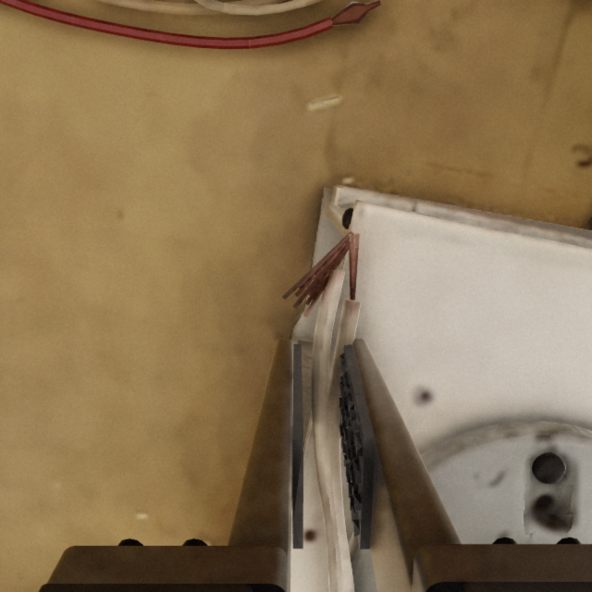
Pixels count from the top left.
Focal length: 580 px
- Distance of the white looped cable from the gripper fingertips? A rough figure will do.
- 17 centimetres
